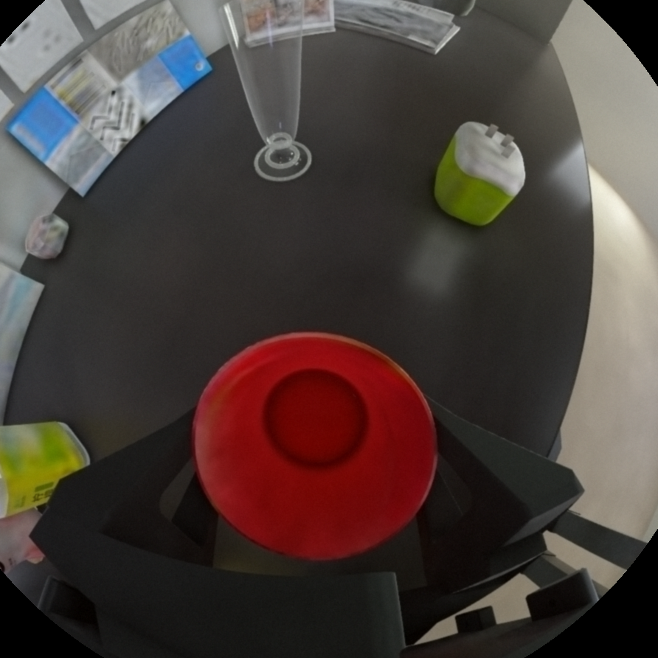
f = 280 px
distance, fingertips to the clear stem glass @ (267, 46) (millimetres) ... 181
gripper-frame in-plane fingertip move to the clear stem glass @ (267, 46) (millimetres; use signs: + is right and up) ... (-25, 163)
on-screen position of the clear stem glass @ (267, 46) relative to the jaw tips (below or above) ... above
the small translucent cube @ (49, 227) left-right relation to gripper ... left
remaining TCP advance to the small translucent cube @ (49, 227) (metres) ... 0.127
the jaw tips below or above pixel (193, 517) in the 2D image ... above
